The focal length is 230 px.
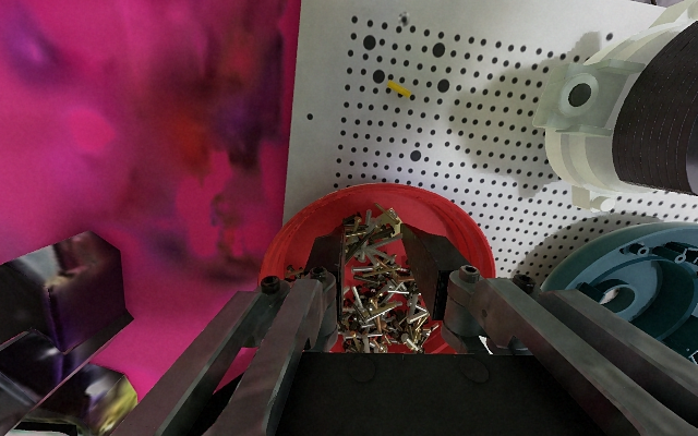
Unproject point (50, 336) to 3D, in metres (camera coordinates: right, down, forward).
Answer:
(-0.181, 0.072, 0.140)

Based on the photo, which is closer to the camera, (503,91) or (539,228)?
(503,91)

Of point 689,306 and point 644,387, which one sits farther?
point 689,306

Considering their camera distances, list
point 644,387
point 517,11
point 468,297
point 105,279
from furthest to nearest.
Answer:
point 105,279
point 517,11
point 468,297
point 644,387

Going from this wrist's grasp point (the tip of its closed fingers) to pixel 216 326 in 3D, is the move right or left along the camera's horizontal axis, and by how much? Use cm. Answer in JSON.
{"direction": "left", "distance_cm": 3.8}

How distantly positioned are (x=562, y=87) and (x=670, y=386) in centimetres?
8.3

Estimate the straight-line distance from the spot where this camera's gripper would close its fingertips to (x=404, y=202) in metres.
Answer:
0.024

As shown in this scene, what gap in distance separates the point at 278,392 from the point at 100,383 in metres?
0.288

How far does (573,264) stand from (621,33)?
0.116 meters

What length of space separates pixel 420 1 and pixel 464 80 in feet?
0.133

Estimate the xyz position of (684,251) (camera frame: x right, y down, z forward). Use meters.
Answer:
(0.176, 0.017, 0.121)

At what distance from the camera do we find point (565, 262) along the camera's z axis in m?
0.137

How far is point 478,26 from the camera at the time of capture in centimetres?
10.9

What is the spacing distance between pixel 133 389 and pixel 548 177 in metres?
0.376

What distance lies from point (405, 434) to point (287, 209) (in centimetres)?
12.3

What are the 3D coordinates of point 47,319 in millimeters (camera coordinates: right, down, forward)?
(-177, 60, 135)

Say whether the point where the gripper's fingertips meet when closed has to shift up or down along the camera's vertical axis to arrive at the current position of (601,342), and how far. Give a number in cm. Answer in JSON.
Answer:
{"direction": "down", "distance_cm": 1.7}

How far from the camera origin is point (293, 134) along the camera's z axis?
0.414ft

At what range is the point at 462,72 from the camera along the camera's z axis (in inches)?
4.55

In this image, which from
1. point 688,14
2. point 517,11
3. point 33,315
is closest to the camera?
point 688,14

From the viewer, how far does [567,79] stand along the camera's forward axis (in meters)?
0.076

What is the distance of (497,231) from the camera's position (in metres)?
0.145

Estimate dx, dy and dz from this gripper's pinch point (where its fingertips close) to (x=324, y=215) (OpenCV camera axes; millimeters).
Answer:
(-29, -7, 6)

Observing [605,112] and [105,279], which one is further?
[105,279]

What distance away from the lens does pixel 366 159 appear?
13.0 centimetres

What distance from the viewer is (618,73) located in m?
0.076

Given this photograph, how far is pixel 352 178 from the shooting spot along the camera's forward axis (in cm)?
13.4
